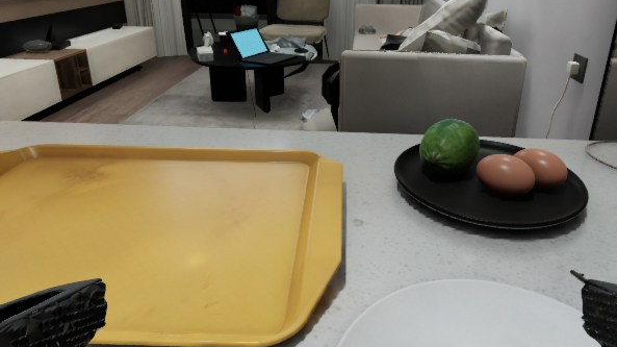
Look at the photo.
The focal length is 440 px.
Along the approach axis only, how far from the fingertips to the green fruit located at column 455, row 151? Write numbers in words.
three hundred eighty-one millimetres
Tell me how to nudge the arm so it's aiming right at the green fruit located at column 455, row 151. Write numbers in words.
one hundred twenty-nine millimetres right / four millimetres up
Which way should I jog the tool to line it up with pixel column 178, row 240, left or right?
left
